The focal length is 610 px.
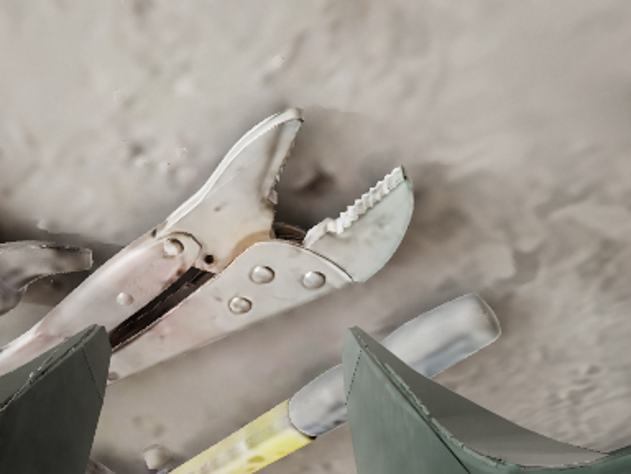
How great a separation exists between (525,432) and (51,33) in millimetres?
164

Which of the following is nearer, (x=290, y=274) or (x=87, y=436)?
(x=87, y=436)

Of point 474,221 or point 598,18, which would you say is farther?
point 474,221

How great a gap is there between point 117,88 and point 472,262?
145mm

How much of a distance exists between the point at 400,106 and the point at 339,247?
0.170ft

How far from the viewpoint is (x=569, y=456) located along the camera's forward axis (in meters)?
0.071

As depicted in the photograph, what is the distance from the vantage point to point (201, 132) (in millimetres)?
198

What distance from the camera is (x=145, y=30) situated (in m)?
0.176

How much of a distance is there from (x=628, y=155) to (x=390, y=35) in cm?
9.5

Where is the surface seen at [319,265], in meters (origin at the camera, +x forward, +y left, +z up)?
(0.215, -0.001, -0.010)

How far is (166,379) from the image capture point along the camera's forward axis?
27.6 cm

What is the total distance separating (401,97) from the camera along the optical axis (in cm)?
19.5

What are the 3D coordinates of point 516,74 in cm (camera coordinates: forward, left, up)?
(19.2, -6.2, 5.0)

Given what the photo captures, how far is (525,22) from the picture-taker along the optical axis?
18.1 centimetres

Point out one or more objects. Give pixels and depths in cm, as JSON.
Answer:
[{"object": "silver locking pliers", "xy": [242, 259], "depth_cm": 21.2}]

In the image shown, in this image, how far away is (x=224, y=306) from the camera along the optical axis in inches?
8.86

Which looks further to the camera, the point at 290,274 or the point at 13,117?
the point at 290,274

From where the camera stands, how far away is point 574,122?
203 millimetres
